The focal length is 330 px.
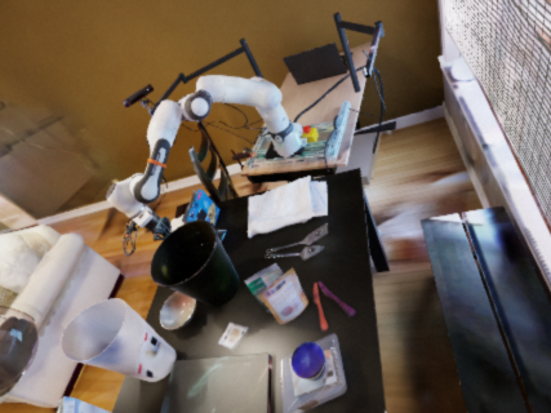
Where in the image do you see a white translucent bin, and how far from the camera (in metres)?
(130, 337), 1.006 metres

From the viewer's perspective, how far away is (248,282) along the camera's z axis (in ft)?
3.504

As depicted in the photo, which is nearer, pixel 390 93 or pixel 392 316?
pixel 392 316

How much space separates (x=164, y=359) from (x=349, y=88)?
167.8cm

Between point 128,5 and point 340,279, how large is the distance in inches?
88.24

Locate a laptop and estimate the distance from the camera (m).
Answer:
[305, 72], 2.131 m

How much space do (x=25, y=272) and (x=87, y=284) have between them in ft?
1.356

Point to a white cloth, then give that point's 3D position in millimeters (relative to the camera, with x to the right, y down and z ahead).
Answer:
[298, 207], at (100, 3, 1448)

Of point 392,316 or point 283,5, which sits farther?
point 283,5

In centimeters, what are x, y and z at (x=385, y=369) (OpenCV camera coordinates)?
(52.5, 78.4, 160.7)

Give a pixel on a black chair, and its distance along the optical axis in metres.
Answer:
(212, 172), 1.809 metres

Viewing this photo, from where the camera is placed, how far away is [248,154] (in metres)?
1.817

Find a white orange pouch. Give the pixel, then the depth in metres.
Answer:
(279,293), 1.047 metres

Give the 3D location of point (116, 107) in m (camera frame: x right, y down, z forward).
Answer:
(-1.354, -0.841, 2.798)

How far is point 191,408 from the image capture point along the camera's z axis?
104.4 cm

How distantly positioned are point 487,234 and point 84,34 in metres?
2.787

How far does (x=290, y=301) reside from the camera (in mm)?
1084

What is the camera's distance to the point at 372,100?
2535 millimetres

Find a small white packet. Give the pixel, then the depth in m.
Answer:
(230, 342), 1.165 m

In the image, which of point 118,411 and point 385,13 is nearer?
point 118,411

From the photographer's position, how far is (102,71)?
8.395 feet

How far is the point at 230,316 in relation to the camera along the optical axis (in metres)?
1.240

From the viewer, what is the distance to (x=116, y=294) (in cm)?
276.7
